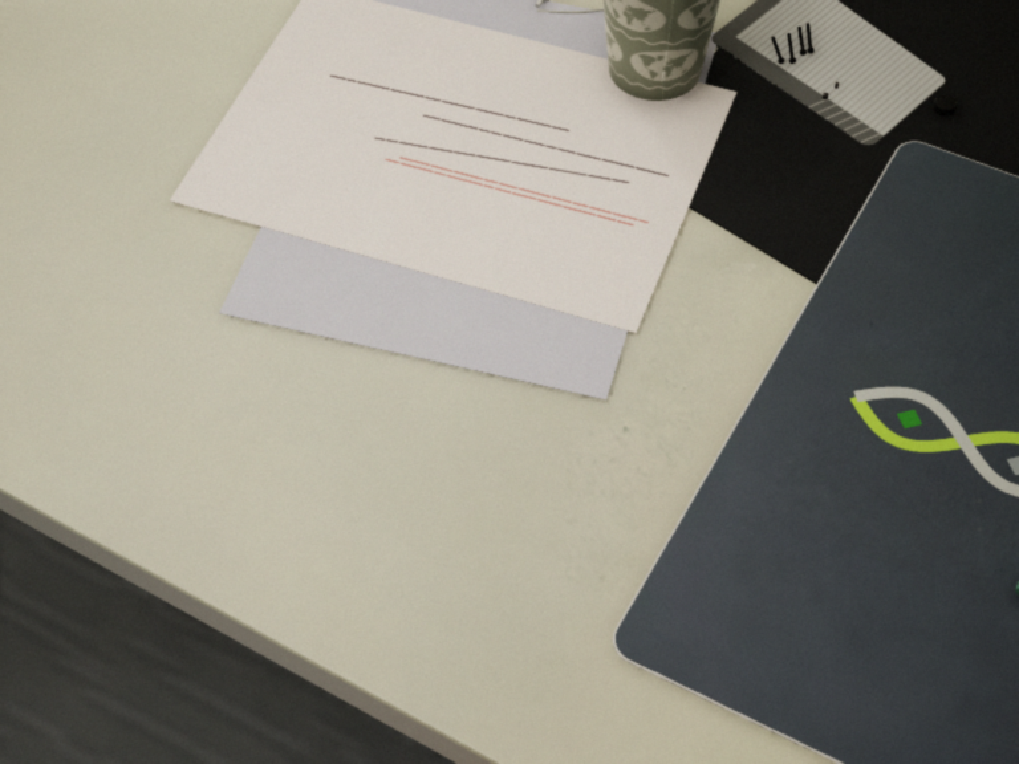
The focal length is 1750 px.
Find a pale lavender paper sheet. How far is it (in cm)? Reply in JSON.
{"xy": [447, 321], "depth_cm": 94.3}
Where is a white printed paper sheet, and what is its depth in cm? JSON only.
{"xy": [406, 189], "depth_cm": 100.0}
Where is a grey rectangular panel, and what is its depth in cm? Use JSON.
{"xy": [871, 105], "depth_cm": 103.7}
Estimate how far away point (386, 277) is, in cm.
96.1
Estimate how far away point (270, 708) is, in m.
1.620
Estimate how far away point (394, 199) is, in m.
0.995
